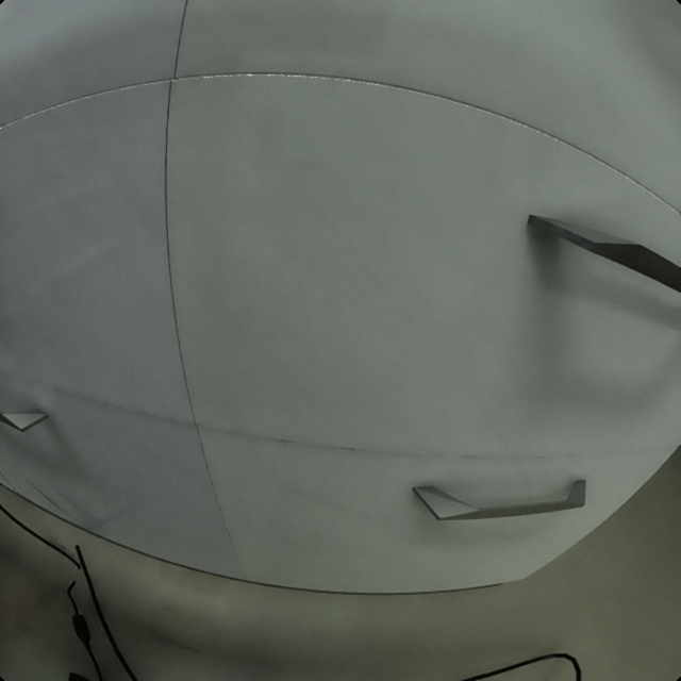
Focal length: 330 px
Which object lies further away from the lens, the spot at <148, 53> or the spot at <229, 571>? The spot at <229, 571>.
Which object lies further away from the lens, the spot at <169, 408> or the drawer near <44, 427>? The drawer near <44, 427>.
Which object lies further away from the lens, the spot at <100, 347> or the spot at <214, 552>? The spot at <214, 552>.
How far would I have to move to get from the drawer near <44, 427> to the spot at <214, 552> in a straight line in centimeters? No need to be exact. About 25 centimeters.
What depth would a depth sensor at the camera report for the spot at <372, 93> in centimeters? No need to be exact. About 9 centimeters.
